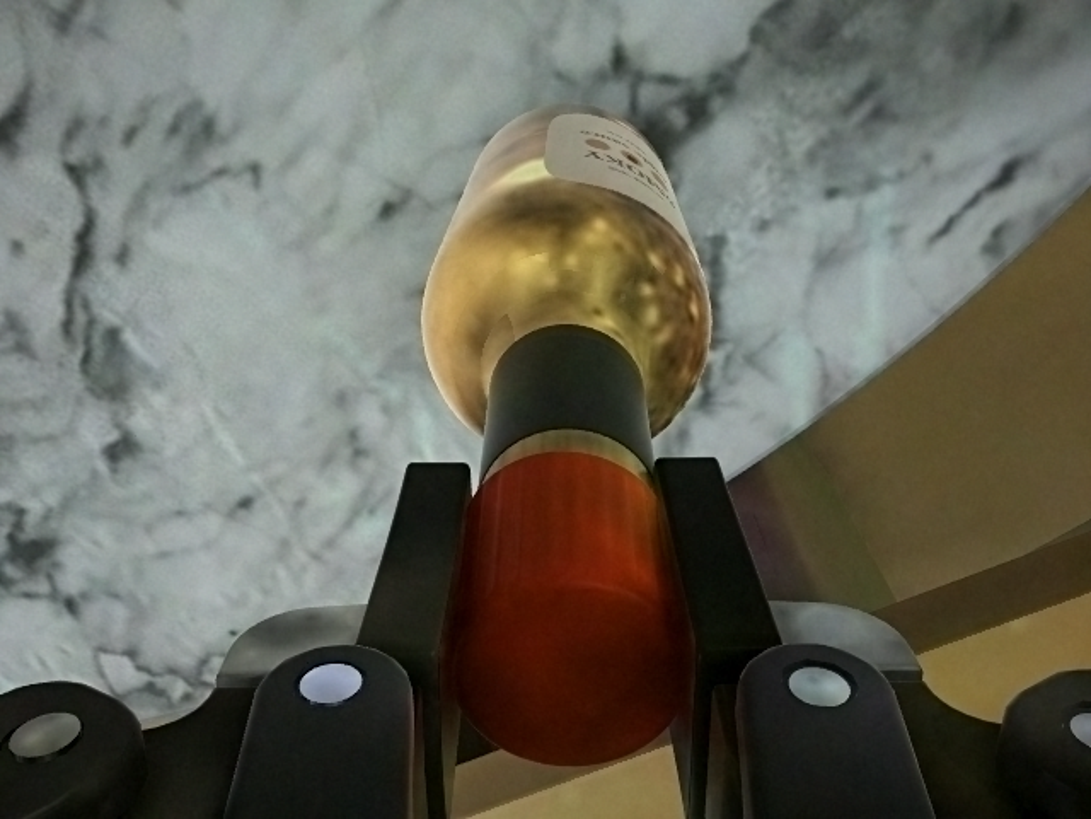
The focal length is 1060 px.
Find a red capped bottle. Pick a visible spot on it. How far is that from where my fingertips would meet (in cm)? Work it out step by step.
Where the fingertips would meet: at (563, 536), depth ≈ 12.4 cm
Red capped bottle: at (556, 326), depth ≈ 14.6 cm
Ahead = object depth - fingertip depth = 14.6 - 12.4 = 2.2 cm
Right of the fingertips ≈ -0.1 cm
Down from the fingertips ≈ -2.6 cm
Total distance = √(ahead² + right² + down²) = √(2.2² + (-0.1)² + (-2.6)²) = 3.4 cm
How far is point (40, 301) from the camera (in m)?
0.30
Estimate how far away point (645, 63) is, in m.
0.27
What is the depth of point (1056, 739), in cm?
7.2
